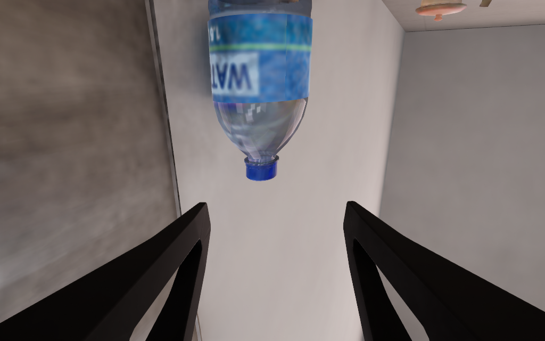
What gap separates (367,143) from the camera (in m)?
1.14

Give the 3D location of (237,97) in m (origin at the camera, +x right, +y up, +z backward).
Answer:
(-0.028, 0.058, -0.223)

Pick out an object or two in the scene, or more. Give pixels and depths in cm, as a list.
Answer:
- pink round cover (424, 11): 55.4 cm
- clear water bottle (241, 74): 21.6 cm

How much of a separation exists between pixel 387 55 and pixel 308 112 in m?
0.98

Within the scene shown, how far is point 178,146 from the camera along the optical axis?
23.9 cm

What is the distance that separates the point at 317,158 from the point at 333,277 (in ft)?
1.75

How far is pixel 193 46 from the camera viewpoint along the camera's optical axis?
0.778 ft

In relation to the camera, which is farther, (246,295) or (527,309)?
(246,295)

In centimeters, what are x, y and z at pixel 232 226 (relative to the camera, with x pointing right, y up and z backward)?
(-4.7, -6.6, -33.5)

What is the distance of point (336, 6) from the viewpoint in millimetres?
543

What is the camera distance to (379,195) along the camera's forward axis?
1938mm

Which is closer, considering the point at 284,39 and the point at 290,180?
the point at 284,39

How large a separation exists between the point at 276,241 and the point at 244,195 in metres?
0.15

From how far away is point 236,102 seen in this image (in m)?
0.23

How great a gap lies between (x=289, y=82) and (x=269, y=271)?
32.3 centimetres

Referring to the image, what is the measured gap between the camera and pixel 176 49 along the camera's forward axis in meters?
0.22

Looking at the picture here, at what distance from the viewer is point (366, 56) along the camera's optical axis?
2.852 ft

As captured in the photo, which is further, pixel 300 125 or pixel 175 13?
pixel 300 125
